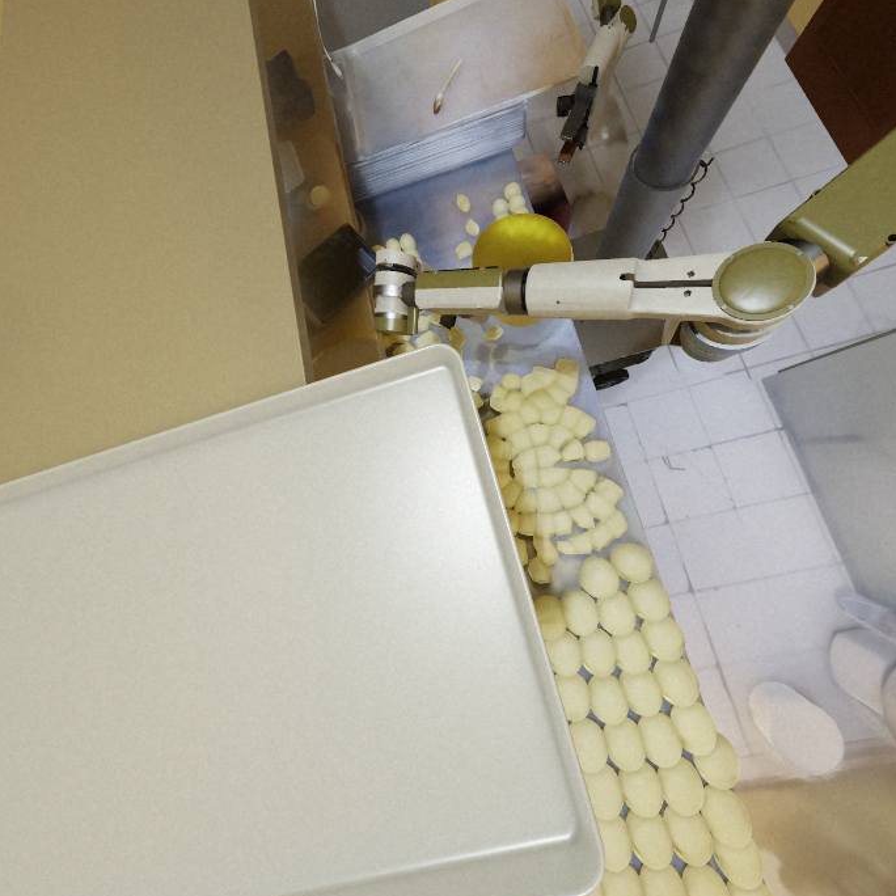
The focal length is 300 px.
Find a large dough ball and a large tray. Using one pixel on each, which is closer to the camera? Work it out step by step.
Large dough ball: pixel (621, 620), depth ≈ 61.5 cm
Large tray: pixel (402, 81), depth ≈ 84.2 cm
Comparison: 61.5 < 84.2
Closer to the camera: large dough ball
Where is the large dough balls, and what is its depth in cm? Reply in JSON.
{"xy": [681, 786], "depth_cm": 56.3}
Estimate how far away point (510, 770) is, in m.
0.22
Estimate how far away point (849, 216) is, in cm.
24.3
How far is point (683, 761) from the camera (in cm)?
58.5
